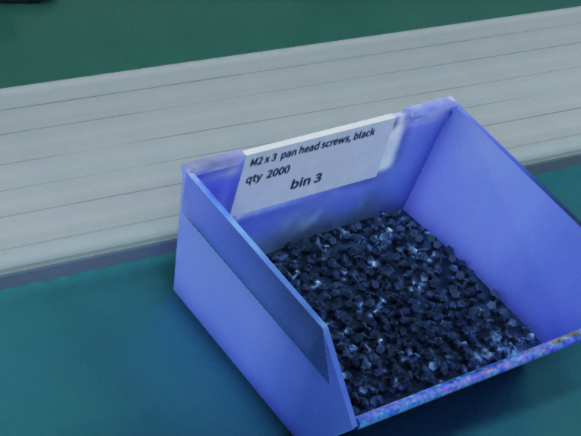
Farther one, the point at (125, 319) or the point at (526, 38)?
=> the point at (526, 38)
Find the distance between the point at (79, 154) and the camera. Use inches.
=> around 22.2 inches
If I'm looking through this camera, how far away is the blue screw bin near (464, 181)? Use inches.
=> around 22.3 inches
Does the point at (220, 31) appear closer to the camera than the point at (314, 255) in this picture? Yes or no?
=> no
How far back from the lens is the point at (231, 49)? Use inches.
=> around 27.2 inches
